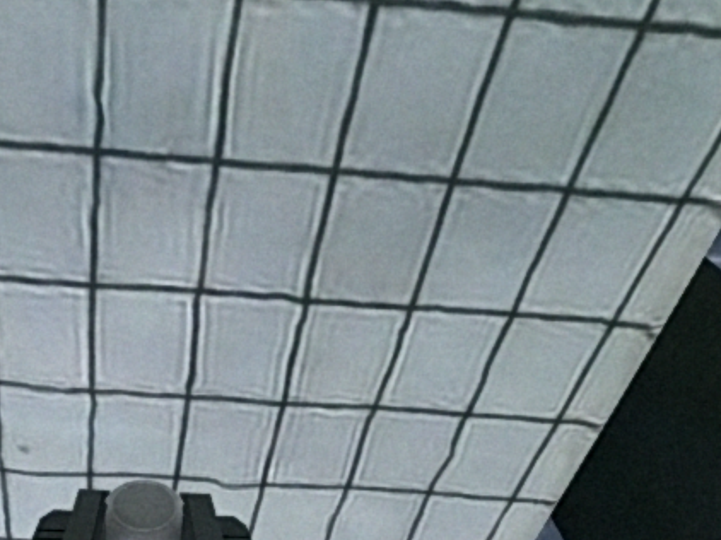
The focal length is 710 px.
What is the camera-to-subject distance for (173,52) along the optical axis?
8.28 inches

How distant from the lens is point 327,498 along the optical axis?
31.9 cm

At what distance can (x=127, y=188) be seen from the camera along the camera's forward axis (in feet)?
0.743

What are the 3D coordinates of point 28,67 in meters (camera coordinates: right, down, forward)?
(-0.096, -0.059, 0.204)

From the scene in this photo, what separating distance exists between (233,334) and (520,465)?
0.478 ft

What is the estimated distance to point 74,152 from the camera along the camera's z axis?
0.218 meters

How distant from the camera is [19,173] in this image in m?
0.216

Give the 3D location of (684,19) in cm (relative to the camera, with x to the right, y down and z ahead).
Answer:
(8.3, -6.5, 24.7)

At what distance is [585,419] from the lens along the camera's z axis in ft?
1.061

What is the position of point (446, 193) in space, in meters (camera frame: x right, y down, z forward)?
(0.024, -0.022, 0.257)

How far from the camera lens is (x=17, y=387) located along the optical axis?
25.3 centimetres

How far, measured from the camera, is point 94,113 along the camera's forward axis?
0.702ft

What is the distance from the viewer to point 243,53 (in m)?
0.217
